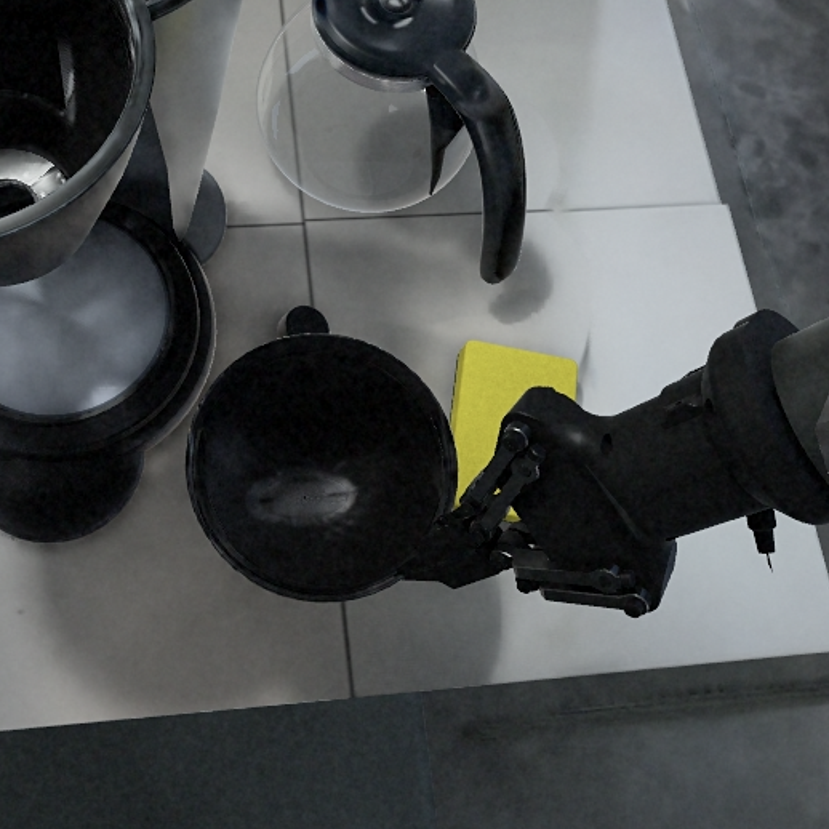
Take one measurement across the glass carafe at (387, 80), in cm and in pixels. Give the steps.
True size ≈ 16.9 cm
Opposite edges: (280, 28), (522, 147)
Size in pixels = √((522 - 280)² + (147 - 28)²) = 270 px
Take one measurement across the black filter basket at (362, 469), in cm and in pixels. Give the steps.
True size ≈ 13.4 cm
Opposite edges: (240, 574), (396, 357)
Size in pixels = √((396 - 240)² + (574 - 357)²) = 267 px
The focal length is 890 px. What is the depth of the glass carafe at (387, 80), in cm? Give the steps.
Depth = focal length × true size / size in pixels = 890 × 16.9 / 270 = 55.7 cm
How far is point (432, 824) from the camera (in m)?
1.02
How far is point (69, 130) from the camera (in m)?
0.40
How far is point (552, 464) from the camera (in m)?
0.34
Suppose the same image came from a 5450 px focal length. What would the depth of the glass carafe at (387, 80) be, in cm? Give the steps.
Depth = focal length × true size / size in pixels = 5450 × 16.9 / 270 = 341.1 cm
